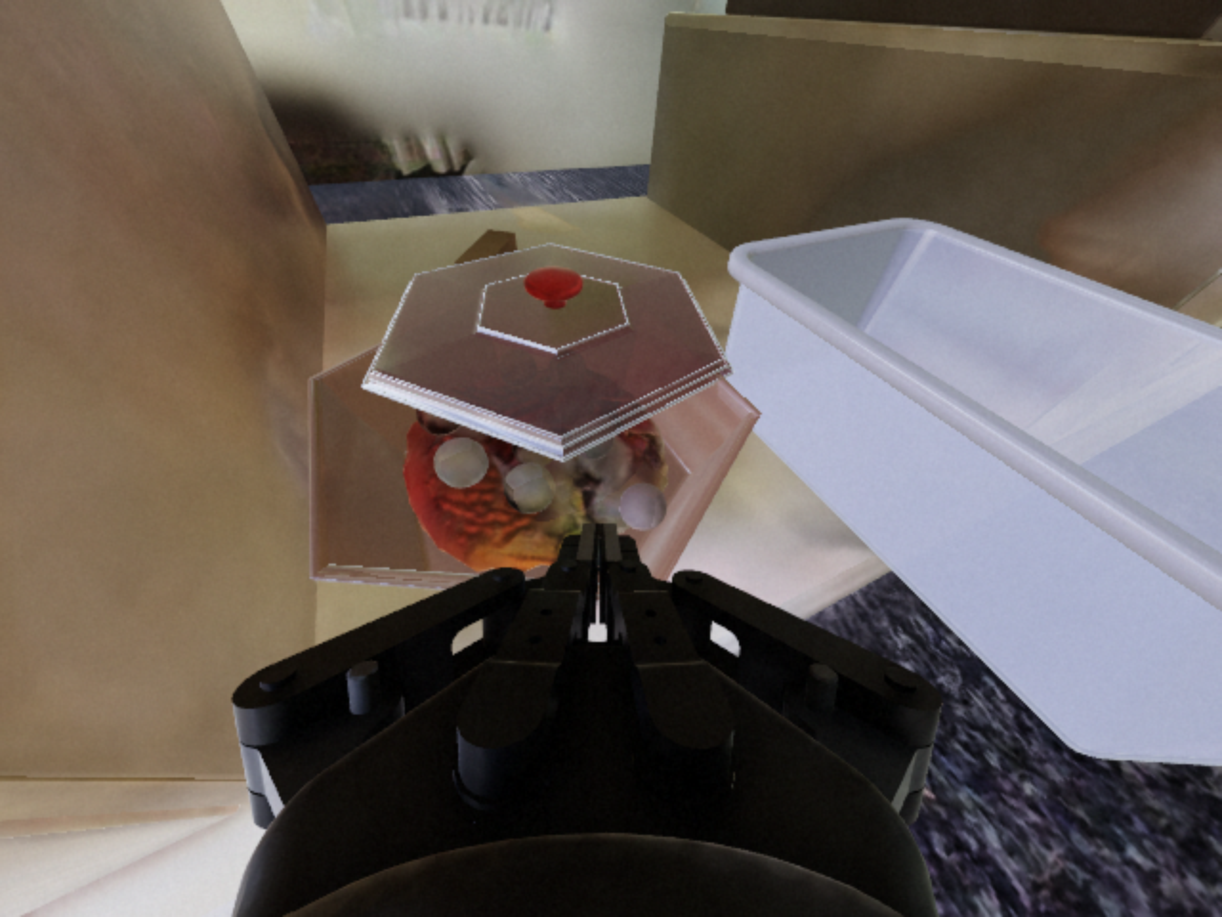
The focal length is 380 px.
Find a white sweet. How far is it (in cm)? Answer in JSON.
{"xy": [468, 465], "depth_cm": 18.8}
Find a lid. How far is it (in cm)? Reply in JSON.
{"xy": [619, 358], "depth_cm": 22.8}
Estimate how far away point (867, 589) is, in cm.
30.1
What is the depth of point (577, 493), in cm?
21.4
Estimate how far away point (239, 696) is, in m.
0.063
